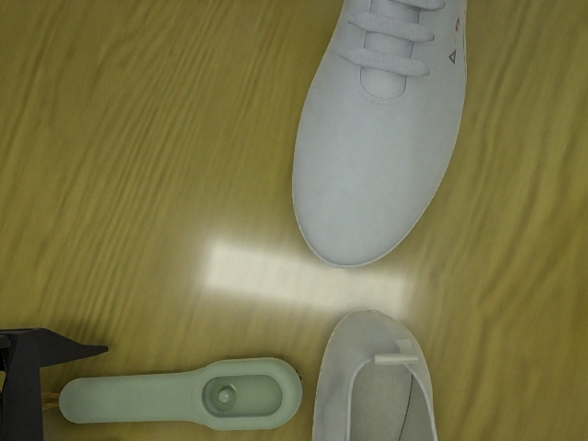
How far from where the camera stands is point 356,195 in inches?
11.56

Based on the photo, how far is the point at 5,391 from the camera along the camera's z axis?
28.5 centimetres

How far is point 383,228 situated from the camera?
301 mm

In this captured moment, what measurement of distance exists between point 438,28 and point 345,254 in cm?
12.1

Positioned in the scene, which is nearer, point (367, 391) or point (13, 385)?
point (13, 385)

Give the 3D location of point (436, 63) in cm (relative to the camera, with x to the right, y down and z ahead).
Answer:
(7.2, -7.9, 29.5)

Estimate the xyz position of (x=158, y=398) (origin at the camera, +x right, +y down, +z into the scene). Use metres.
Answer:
(-0.084, 0.110, 0.362)

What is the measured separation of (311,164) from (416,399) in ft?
0.54

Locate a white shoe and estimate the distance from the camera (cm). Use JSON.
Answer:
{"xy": [375, 133], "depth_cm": 28.7}

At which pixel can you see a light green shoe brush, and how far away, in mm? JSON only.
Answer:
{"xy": [225, 393], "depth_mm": 348}

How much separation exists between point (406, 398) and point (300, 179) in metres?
0.16

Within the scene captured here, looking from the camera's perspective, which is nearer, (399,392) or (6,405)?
(6,405)

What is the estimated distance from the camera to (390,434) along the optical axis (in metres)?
0.37

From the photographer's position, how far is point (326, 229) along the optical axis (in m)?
0.30

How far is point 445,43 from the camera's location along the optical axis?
29.4 centimetres

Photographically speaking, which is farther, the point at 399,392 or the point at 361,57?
the point at 399,392

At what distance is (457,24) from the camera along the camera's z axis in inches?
11.79

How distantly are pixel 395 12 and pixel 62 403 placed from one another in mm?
310

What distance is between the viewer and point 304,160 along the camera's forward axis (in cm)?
30.6
